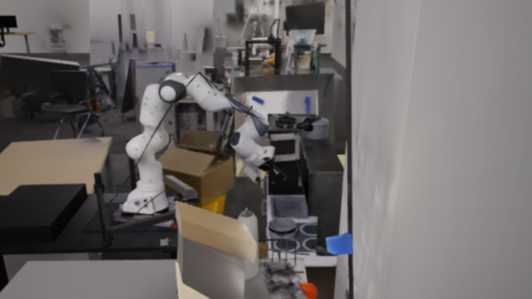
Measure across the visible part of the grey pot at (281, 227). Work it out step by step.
Real size: about 11.9 cm
Opposite edges: (268, 227), (295, 227)
Size in pixels = 295 - 268 = 27 px
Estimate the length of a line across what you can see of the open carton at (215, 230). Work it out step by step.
Real size: about 8.5 cm
Opposite edges: (210, 247), (221, 215)
Size in pixels = sqrt((221 - 210)^2 + (247 - 215)^2) = 34 px
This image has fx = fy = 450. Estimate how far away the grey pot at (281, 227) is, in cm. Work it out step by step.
Depth = focal length * real size / size in pixels = 450 * 11.9 / 27 = 198.3 cm
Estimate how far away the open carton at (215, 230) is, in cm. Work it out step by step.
Depth = focal length * real size / size in pixels = 450 * 8.5 / 34 = 112.5 cm
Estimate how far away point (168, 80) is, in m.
1.950
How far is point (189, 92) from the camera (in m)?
1.998
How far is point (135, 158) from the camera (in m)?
2.080
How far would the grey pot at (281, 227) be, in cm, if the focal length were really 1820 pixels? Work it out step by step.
Depth = focal length * real size / size in pixels = 1820 * 11.9 / 27 = 802.1 cm
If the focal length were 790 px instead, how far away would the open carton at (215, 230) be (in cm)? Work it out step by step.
Depth = focal length * real size / size in pixels = 790 * 8.5 / 34 = 197.5 cm
